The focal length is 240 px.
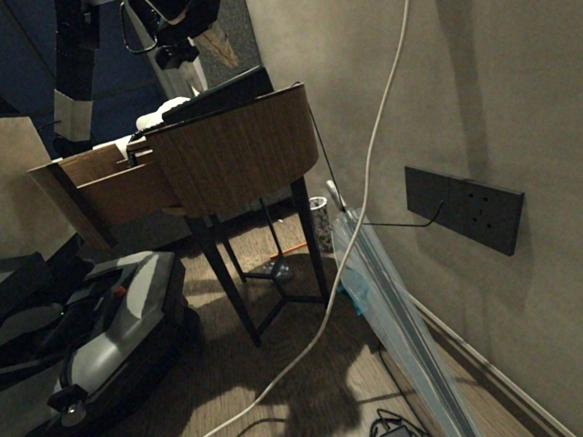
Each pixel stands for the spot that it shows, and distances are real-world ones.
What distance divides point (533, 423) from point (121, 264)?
0.96 meters

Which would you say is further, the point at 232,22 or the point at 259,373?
the point at 232,22

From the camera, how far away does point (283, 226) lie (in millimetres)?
1150

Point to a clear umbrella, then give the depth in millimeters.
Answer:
[419,354], 388 millimeters

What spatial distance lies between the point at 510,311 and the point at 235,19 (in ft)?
3.60

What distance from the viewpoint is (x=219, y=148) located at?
1.168 ft

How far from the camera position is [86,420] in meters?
0.43

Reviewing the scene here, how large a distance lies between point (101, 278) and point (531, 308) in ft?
3.44

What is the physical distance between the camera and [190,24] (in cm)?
31.8

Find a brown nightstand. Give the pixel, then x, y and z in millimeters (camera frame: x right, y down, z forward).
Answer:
(68, 183), at (-334, -53, 344)

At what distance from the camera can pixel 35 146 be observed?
0.44m

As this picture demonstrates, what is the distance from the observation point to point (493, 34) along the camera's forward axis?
0.24 metres

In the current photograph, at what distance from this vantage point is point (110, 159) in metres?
0.58

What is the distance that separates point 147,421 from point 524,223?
0.81 m

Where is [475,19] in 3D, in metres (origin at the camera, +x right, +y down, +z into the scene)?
(0.191, -0.209, 0.251)

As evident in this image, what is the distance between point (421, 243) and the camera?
0.47 metres

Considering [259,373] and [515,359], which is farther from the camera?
[259,373]

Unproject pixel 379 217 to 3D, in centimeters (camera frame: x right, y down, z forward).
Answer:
(21.2, -0.3, 57.3)

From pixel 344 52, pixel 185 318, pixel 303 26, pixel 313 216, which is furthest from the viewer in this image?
pixel 313 216
